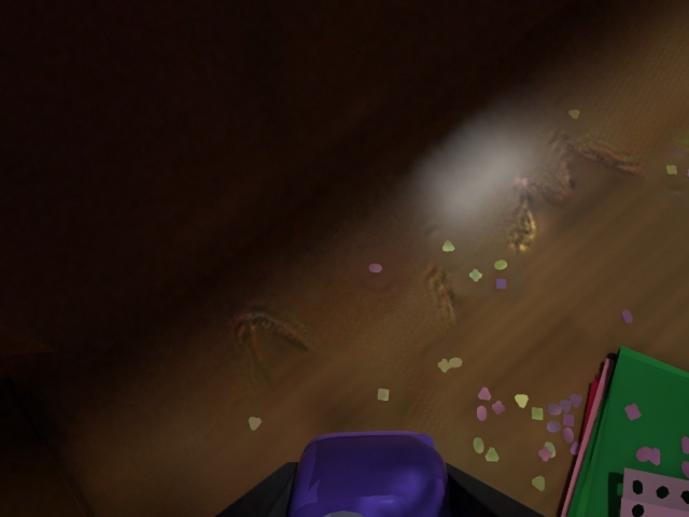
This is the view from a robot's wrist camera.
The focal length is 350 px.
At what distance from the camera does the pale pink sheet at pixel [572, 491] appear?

14.0 cm

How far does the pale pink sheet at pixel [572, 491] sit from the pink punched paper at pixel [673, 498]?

3.4 cm

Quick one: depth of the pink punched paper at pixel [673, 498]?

13.2 cm

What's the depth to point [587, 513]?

13.5 cm

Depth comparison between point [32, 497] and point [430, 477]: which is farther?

point [32, 497]

